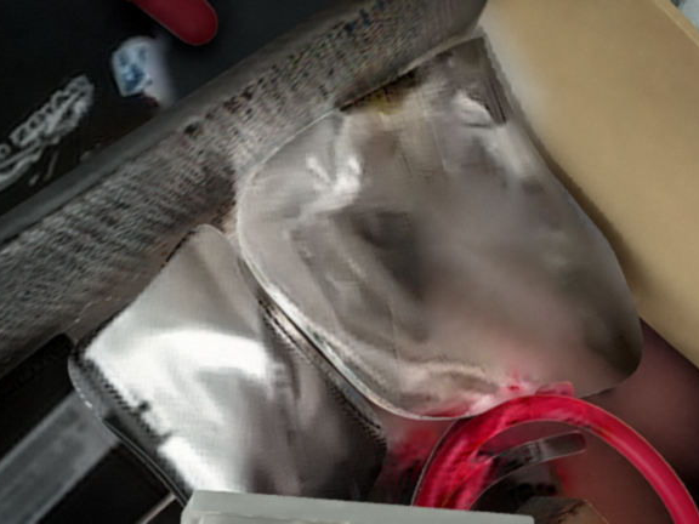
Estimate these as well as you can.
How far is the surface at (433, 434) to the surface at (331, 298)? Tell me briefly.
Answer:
Roughly 0.066 m.
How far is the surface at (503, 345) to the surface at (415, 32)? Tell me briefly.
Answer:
Roughly 0.078 m.
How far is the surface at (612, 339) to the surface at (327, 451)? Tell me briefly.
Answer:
Roughly 0.079 m.
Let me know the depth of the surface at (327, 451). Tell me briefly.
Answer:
About 0.212 m from the camera.
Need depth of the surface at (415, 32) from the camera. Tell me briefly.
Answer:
About 0.202 m.
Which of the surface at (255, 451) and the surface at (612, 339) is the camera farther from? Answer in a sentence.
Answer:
I think the surface at (612, 339).
